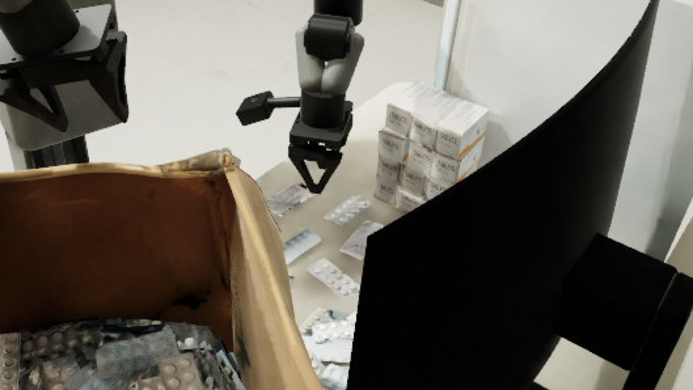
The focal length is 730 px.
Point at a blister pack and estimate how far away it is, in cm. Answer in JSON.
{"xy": [114, 359], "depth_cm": 71.3}
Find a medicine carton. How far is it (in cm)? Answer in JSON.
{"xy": [402, 101], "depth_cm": 106.0}
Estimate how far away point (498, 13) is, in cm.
99.9
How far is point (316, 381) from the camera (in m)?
0.490
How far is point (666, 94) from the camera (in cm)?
91.0
